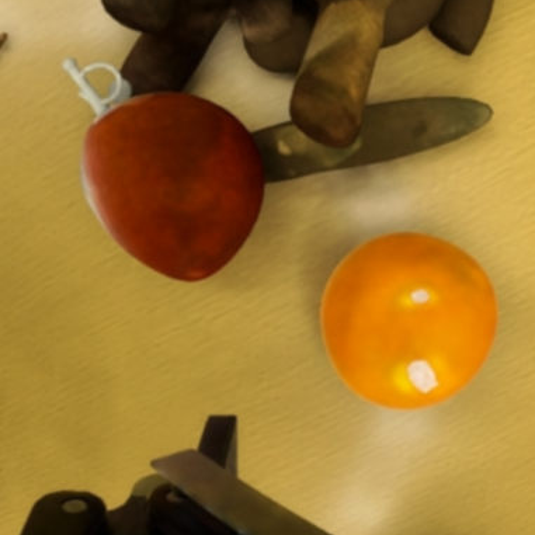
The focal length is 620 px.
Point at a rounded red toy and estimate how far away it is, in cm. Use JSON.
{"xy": [170, 211], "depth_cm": 20.7}
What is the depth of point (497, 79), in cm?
27.1
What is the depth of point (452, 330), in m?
0.231
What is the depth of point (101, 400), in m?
0.298
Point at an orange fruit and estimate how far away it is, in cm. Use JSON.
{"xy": [407, 347], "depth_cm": 23.4}
